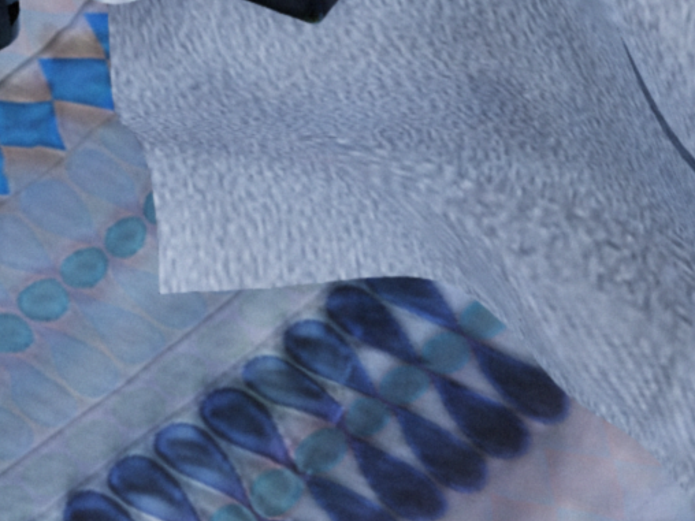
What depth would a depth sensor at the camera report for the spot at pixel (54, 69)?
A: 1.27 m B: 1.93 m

B

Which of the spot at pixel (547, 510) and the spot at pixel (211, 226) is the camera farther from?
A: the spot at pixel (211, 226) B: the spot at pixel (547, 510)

B

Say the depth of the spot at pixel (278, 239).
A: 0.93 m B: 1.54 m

A

